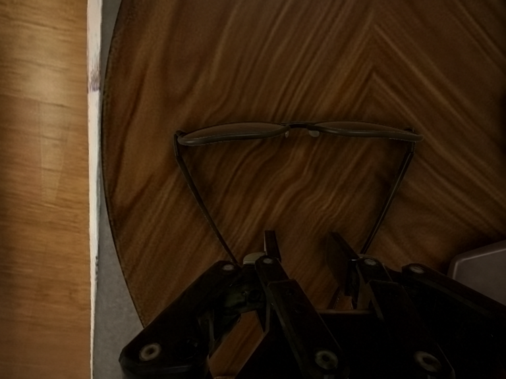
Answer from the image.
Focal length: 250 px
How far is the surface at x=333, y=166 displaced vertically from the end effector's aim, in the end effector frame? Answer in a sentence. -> The TCP, moving up or down in the tool frame to center on the surface at x=333, y=166, needs to go 51 millimetres up.
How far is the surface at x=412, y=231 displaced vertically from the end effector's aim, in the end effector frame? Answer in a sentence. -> The TCP, moving up or down in the tool frame to center on the surface at x=412, y=231, needs to go 6 millimetres up.
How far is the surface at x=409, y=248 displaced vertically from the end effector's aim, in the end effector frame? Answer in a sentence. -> The TCP, moving up or down in the tool frame to center on the surface at x=409, y=248, needs to go 7 millimetres down.
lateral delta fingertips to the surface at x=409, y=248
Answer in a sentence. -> The left/right displacement of the surface at x=409, y=248 relative to the tool tip is 79 millimetres right.
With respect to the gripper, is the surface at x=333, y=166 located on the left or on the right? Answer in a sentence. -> With respect to the fingers, the surface at x=333, y=166 is located on the right.
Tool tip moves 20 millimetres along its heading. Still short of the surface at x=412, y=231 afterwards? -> no
